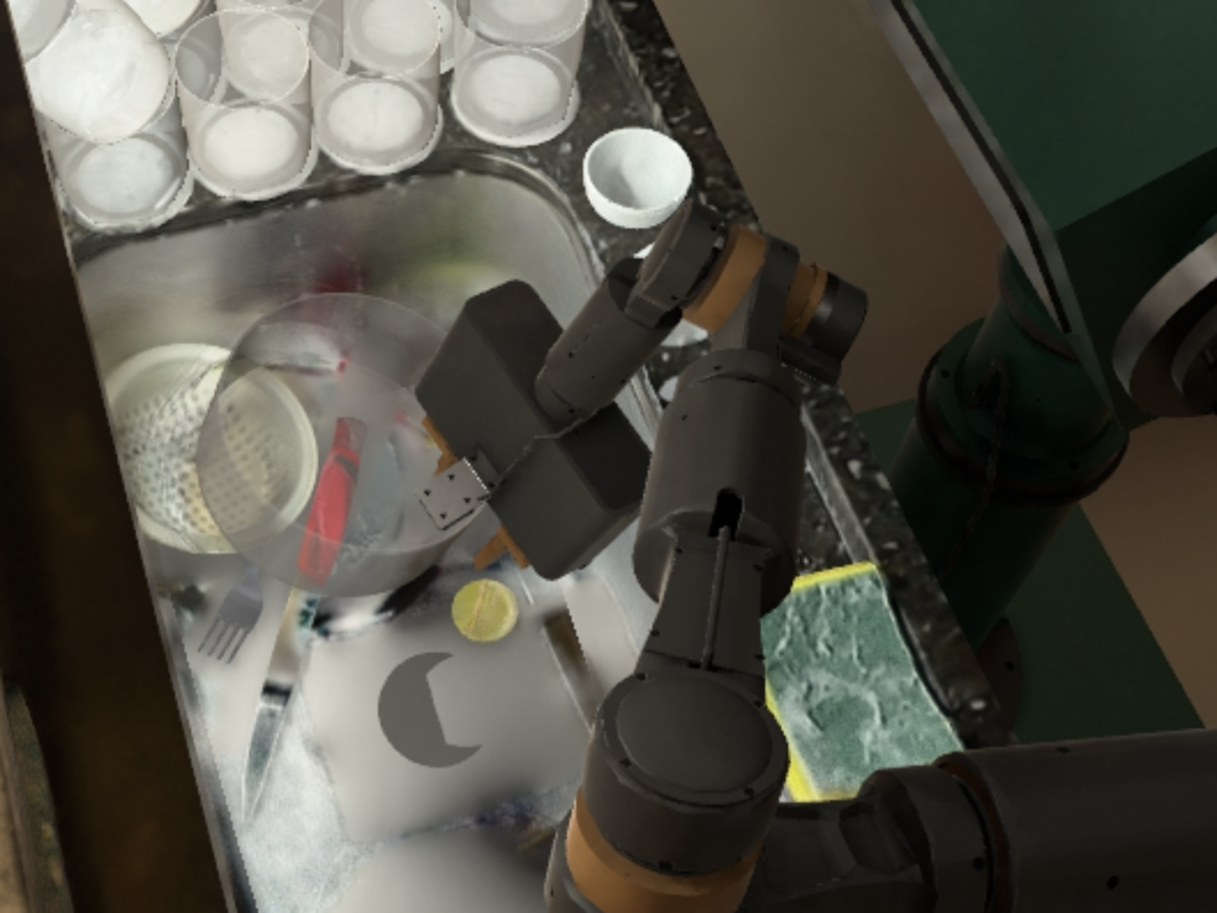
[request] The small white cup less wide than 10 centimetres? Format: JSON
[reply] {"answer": true}
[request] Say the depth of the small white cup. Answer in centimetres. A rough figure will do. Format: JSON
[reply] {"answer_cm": 107}
